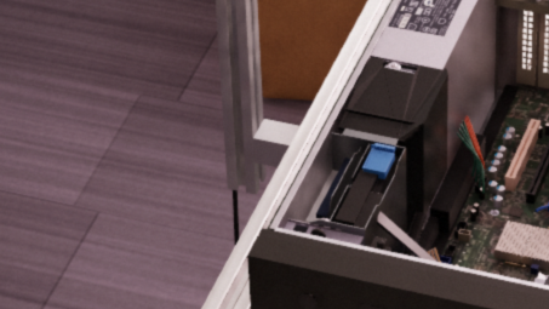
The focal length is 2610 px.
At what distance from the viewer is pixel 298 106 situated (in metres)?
3.69

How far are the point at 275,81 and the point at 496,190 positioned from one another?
1416 millimetres

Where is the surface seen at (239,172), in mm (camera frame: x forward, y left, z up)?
(2484, 33, -17)

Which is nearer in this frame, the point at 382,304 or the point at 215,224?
the point at 382,304

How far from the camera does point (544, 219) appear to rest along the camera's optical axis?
2.26 metres

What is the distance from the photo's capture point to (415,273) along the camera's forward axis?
1993mm

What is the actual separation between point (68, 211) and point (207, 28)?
1.406 ft

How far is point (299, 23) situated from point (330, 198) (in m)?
1.52

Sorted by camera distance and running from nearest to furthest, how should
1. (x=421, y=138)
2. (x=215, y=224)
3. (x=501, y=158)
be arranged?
(x=421, y=138), (x=501, y=158), (x=215, y=224)

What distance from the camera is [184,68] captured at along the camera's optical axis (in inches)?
148.18

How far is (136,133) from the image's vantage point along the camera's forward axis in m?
3.66

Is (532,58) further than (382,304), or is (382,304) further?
(532,58)

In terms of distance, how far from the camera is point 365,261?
200.6cm

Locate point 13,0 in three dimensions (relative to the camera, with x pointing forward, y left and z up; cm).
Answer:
(390.1, 38.8, 22.9)

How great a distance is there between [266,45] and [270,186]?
4.308 ft

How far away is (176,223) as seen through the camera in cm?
351.7

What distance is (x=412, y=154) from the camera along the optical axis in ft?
7.10

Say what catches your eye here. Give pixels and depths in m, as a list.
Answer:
- blue-latched computer module (372, 187): 2.089 m
